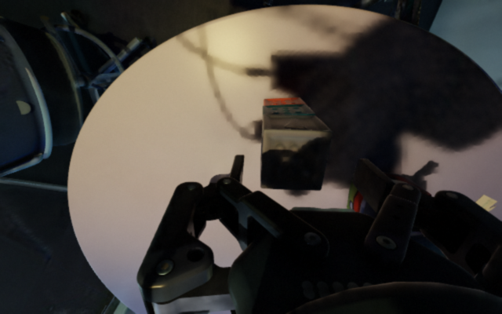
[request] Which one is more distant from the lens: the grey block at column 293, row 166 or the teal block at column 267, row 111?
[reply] teal block
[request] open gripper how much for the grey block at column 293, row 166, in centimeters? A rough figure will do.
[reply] 5
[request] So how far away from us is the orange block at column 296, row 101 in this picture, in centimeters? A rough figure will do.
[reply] 28
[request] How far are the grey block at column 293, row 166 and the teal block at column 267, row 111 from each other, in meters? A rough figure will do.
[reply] 0.08
